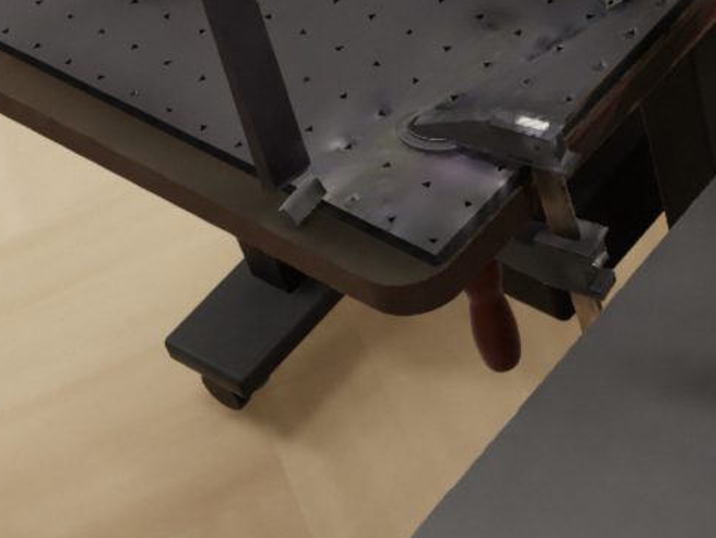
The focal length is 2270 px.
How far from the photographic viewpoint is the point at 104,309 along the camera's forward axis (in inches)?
93.38

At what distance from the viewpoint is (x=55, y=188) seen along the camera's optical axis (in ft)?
8.25

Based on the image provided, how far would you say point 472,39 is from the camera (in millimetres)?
1325

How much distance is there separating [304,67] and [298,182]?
0.09 m

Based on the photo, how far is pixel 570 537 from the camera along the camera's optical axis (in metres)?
1.14

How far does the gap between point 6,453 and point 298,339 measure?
333 mm

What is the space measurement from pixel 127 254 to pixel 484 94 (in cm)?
117.3

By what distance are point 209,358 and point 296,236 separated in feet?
2.97

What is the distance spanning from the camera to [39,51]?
141.3 cm

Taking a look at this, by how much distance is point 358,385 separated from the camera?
221.8 centimetres

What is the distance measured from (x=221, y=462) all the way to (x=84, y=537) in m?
0.15

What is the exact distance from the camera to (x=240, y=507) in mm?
2154

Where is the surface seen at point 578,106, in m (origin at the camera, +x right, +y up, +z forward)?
(0.123, 0.091, 1.268)

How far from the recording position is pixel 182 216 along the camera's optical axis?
7.987 ft

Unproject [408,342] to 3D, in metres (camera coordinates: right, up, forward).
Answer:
(0.050, -0.072, 2.238)

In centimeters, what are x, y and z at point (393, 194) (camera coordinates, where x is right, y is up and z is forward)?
(2.0, 4.1, 125.7)

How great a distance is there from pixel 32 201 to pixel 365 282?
1327mm

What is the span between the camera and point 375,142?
128.8 centimetres
